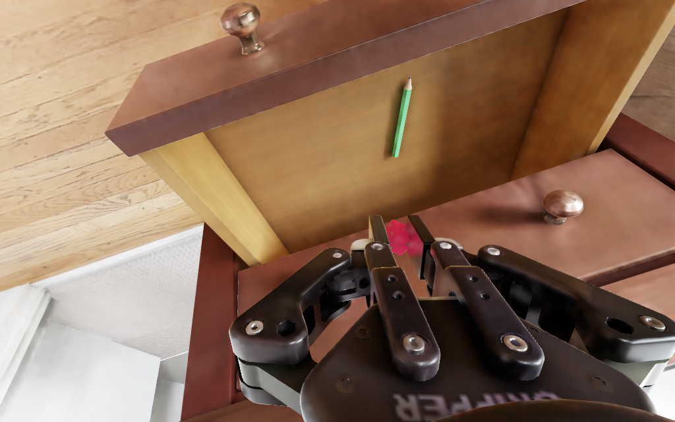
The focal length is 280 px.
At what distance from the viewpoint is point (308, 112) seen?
252 millimetres

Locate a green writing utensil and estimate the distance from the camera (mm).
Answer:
(408,84), 248 mm

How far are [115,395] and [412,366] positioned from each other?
1.802m

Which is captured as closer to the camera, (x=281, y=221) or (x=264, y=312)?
(x=264, y=312)

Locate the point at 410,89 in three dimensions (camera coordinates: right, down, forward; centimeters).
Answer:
(6.7, -11.0, 25.1)

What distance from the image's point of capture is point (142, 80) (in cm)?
19.3

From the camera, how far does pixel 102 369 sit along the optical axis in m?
1.258

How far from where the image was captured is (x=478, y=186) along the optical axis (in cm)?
39.0

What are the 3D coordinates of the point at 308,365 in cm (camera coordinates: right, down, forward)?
(-0.8, 4.4, 8.0)

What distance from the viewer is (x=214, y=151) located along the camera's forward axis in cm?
25.4

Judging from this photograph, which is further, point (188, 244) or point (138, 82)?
point (188, 244)

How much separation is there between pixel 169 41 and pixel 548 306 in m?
0.720

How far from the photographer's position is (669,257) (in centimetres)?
19.3

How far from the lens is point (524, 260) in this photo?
0.111 m

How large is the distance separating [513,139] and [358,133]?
203 mm

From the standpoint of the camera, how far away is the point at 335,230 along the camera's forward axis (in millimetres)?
390

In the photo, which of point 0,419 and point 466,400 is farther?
point 0,419

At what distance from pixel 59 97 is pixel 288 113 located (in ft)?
2.138
